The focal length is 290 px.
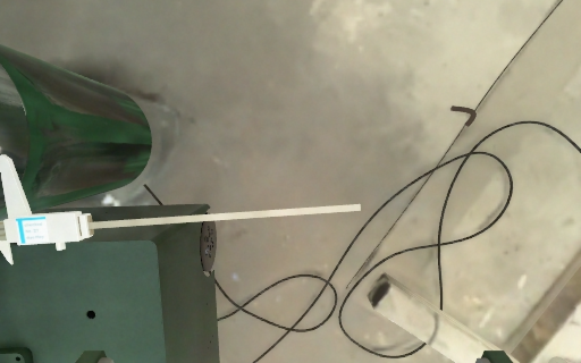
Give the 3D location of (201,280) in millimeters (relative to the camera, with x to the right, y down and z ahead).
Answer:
(-173, 193, 556)

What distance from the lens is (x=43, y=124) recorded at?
367 millimetres

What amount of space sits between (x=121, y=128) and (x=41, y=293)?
0.996 ft

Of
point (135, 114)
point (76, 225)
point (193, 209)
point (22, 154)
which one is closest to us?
point (76, 225)

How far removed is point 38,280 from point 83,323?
82 mm

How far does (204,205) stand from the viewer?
0.615 meters

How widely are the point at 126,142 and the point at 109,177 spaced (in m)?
0.075

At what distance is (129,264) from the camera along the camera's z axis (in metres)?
0.377

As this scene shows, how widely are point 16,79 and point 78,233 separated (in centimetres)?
20.8

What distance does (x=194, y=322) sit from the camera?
51.0 centimetres

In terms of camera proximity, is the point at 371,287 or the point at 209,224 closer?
the point at 209,224

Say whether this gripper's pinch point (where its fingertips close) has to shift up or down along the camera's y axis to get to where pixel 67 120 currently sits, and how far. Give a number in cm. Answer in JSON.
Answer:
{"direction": "up", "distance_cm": 13.3}

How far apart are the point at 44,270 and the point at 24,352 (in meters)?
0.115

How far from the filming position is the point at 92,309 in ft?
1.256

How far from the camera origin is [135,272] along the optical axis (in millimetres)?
378

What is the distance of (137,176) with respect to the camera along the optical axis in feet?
2.248

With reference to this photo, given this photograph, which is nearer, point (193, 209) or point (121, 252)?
point (121, 252)

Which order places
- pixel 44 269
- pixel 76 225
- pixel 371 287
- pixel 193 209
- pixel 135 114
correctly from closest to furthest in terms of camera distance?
pixel 76 225 → pixel 44 269 → pixel 193 209 → pixel 135 114 → pixel 371 287

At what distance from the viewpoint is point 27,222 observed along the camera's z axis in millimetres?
308

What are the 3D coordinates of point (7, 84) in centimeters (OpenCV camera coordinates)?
(-32.1, -11.0, 32.5)

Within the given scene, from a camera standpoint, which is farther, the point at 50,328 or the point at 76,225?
the point at 50,328

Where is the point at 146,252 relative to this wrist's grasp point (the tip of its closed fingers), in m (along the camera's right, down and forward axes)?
(-0.189, 0.047, 0.289)

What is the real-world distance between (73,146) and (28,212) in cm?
14.3

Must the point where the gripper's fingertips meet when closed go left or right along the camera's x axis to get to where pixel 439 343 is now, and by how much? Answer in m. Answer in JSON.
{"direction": "right", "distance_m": 0.346}

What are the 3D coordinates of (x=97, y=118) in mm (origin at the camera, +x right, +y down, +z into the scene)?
(-325, -106, 480)

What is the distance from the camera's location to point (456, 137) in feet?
2.234

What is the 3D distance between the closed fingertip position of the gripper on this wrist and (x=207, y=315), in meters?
0.575
